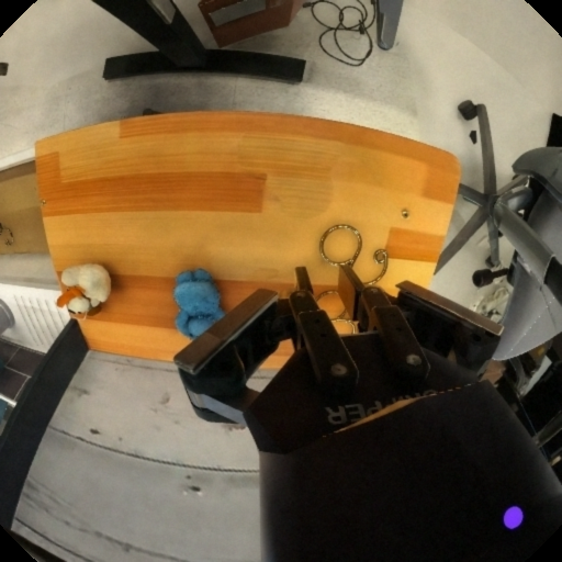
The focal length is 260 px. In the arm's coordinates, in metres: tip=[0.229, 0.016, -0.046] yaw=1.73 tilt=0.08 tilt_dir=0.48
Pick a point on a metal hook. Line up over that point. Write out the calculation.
Metal hook: at (340, 226)
Going straight down, the gripper lands at: (311, 251)
Error right in the picture: about 0.023 m
Error up in the picture: about 0.022 m
Picture right, in the arm's axes = (cos(yaw), sin(yaw)) = (cos(1.73), sin(1.73)) = (-0.159, 0.987)
Picture up, in the arm's axes = (-sin(yaw), cos(yaw)) = (-0.987, -0.159)
Move = error right * picture right + error up * picture up = 0.023 * (-0.159, 0.987) + 0.022 * (-0.987, -0.159) = (-0.025, 0.019) m
Target = tip + move = (0.229, 0.016) + (-0.025, 0.019) = (0.204, 0.035) m
Length of the move = sqrt((-0.025)^2 + 0.019^2) = 0.031 m
Lined up to begin with (within 0.02 m)? 0.031 >= 0.02, so no
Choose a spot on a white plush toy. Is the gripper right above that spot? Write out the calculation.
White plush toy: at (85, 284)
Going straight down, the gripper lands at: (311, 251)
Error right in the picture: about -0.197 m
Error up in the picture: about -0.003 m
Picture right, in the arm's axes = (cos(yaw), sin(yaw)) = (cos(1.73), sin(1.73)) = (-0.159, 0.987)
Picture up, in the arm's axes = (-sin(yaw), cos(yaw)) = (-0.987, -0.159)
Move = error right * picture right + error up * picture up = -0.197 * (-0.159, 0.987) + (-0.003) * (-0.987, -0.159) = (0.034, -0.194) m
Target = tip + move = (0.229, 0.016) + (0.034, -0.194) = (0.263, -0.178) m
Length of the move = sqrt(0.034^2 + (-0.194)^2) = 0.197 m
Lined up (within 0.02 m)? 0.197 >= 0.02, so no
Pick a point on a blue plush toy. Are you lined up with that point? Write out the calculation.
Blue plush toy: at (190, 293)
Going straight down, the gripper lands at: (311, 251)
Error right in the picture: about -0.099 m
Error up in the picture: about -0.019 m
Picture right, in the arm's axes = (cos(yaw), sin(yaw)) = (cos(1.73), sin(1.73)) = (-0.159, 0.987)
Picture up, in the arm's axes = (-sin(yaw), cos(yaw)) = (-0.987, -0.159)
Move = error right * picture right + error up * picture up = -0.099 * (-0.159, 0.987) + (-0.019) * (-0.987, -0.159) = (0.034, -0.095) m
Target = tip + move = (0.229, 0.016) + (0.034, -0.095) = (0.263, -0.079) m
Length of the move = sqrt(0.034^2 + (-0.095)^2) = 0.101 m
Lined up (within 0.02 m)? 0.101 >= 0.02, so no
